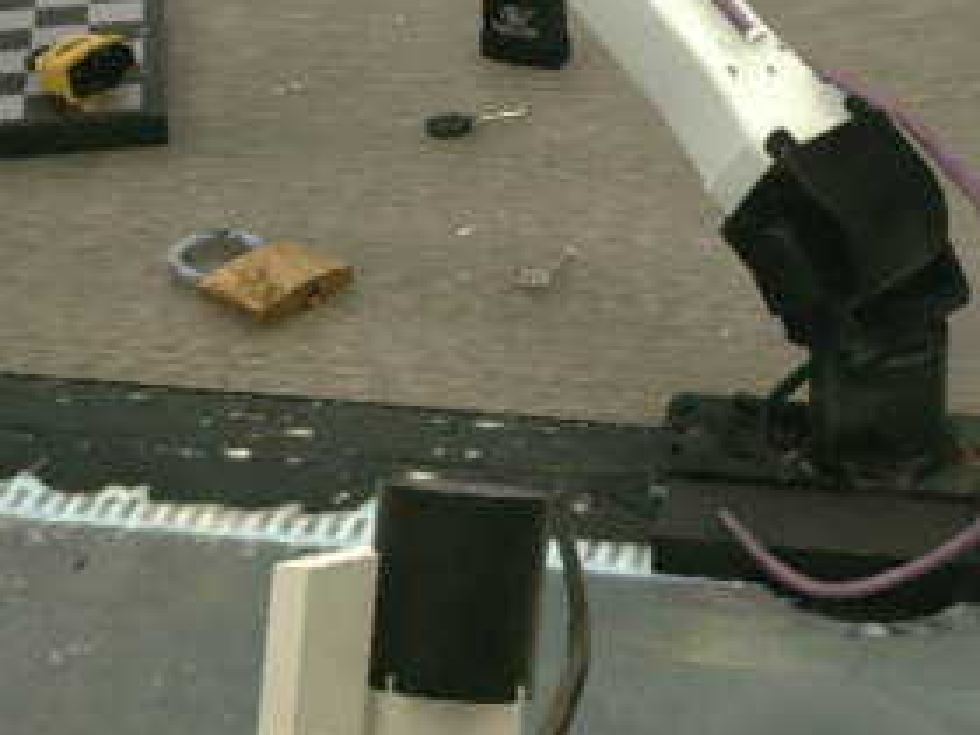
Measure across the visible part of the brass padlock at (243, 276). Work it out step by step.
Actual span ~ 9.5 cm
Edges: (168, 261), (332, 294)
Span in the image = sqrt((332 - 168)**2 + (294 - 261)**2) = 167 px
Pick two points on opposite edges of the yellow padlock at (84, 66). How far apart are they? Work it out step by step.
Actual span ~ 6.0 cm
Edges: (39, 82), (132, 50)
Span in the image = sqrt((132 - 39)**2 + (82 - 50)**2) = 98 px
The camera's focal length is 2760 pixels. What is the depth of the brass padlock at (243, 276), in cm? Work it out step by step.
Distance = focal length * actual span / span in the image = 2760 * 9.5 / 167 = 157.0 cm
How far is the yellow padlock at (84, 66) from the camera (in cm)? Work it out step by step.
Distance = focal length * actual span / span in the image = 2760 * 6.0 / 98 = 169.0 cm
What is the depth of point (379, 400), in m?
1.38
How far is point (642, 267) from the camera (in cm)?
149.2
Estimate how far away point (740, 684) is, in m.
1.14
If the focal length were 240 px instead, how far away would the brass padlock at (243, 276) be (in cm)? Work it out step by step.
Distance = focal length * actual span / span in the image = 240 * 9.5 / 167 = 13.7 cm
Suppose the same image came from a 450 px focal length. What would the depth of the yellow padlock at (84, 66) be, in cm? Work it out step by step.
Distance = focal length * actual span / span in the image = 450 * 6.0 / 98 = 27.6 cm
